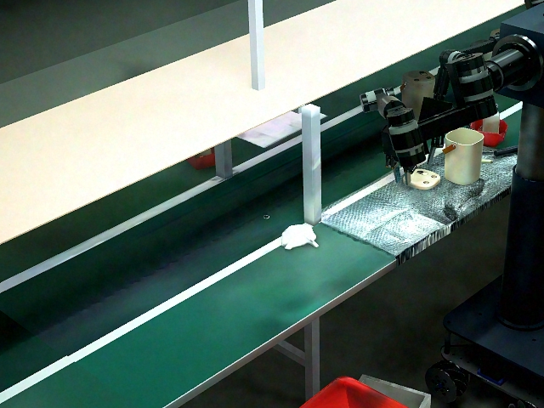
How distant is the light grey upright post at pixel (311, 196) from the cream container at pixel (460, 162)?
0.55 m
How distant is the surface at (203, 348) from the surface at (506, 254)?
1.24 m
How distant is the surface at (158, 330) from the surface at (464, 165)?
1.21 m
